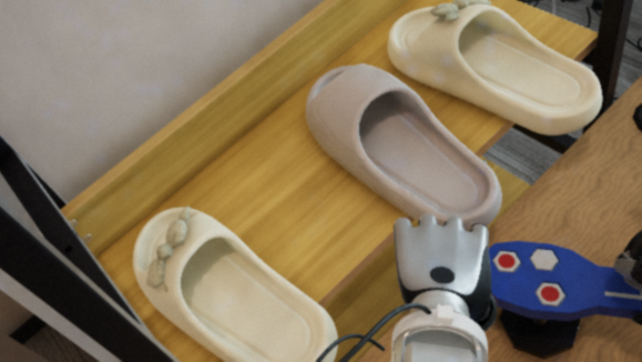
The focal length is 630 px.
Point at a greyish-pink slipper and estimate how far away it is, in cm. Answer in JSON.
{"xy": [364, 97], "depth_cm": 64.7}
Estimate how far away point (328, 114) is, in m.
0.676
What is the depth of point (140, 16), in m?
0.661
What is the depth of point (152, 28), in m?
0.678
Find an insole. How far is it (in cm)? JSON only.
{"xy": [519, 294], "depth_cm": 55.8}
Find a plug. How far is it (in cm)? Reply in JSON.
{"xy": [543, 263], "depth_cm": 57.0}
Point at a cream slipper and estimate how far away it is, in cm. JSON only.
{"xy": [481, 52], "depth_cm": 71.1}
